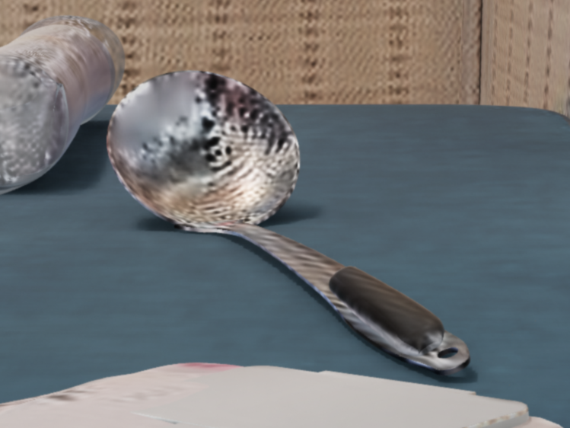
Looking at this photo, is the silver ladle at (235, 171) or the point at (242, 68) farther from where the picture was taken?
Answer: The point at (242, 68).
Estimate the distance between the camera and the point at (308, 71). (in centimeters) Round it.
Answer: Roughly 126 centimeters.
Could you estimate how far the point at (214, 107) is from the camera in centimeters? Round it.
Answer: Roughly 75 centimeters.
Find the distance between the point at (253, 126) and the camera. (in centimeters) Round it.
Answer: Roughly 75 centimeters.
Is the point at (396, 346) more distant from the camera than 100 centimeters?
Answer: Nope.
Could you estimate how far the point at (362, 381) is from the camera in centimeters? Round it.
Answer: Roughly 40 centimeters.
In three-dimensional space, how far apart are the silver ladle at (235, 171) and the point at (308, 71) in centimeters? Round it.
Answer: Roughly 53 centimeters.
